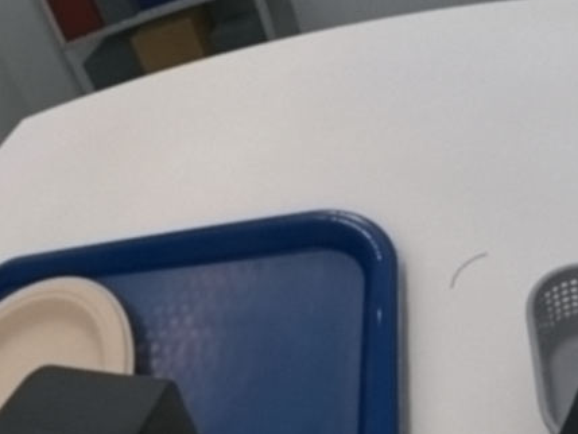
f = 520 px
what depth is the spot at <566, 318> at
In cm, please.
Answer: 22.6 cm
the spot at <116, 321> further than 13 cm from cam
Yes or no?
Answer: yes
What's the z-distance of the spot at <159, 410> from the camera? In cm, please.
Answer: 4.9 cm
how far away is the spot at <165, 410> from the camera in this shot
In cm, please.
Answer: 5.0 cm
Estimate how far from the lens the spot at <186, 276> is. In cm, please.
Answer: 37.5 cm
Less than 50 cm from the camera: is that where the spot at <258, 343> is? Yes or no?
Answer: yes
